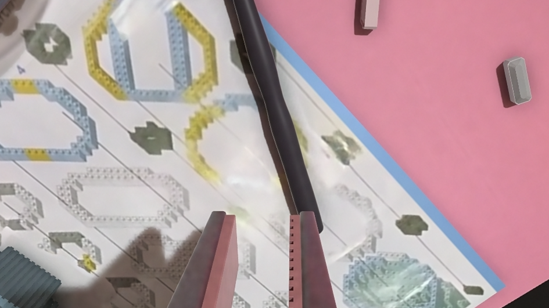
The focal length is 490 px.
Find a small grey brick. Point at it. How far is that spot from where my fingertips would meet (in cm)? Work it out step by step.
Where the fingertips would meet: at (263, 244), depth ≈ 15.1 cm
Small grey brick: at (521, 78), depth ≈ 21.6 cm
Ahead = object depth − fingertip depth = 21.6 − 15.1 = 6.5 cm
Right of the fingertips ≈ 10.9 cm
Down from the fingertips ≈ -6.7 cm
Straight-line distance = √(ahead² + right² + down²) = √(6.5² + 10.9² + (-6.7)²) = 14.4 cm
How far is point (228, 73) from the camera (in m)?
0.220
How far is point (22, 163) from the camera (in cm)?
23.7
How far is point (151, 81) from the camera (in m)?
0.221
